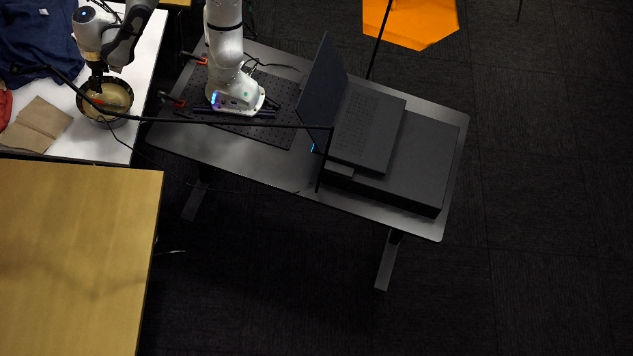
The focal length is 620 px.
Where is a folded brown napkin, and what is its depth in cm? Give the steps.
Position in the image: (40, 119)
Edges: (17, 148), (54, 105)
Size in pixels = √((54 − 17)² + (148 − 105)²) = 57 px
True size ≈ 21.6 cm
Distance = focal length × true size / size in pixels = 620 × 21.6 / 57 = 234.9 cm
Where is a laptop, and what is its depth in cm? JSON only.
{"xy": [325, 99], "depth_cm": 217.6}
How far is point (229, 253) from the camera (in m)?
2.912
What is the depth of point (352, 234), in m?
3.062
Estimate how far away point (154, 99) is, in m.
3.246
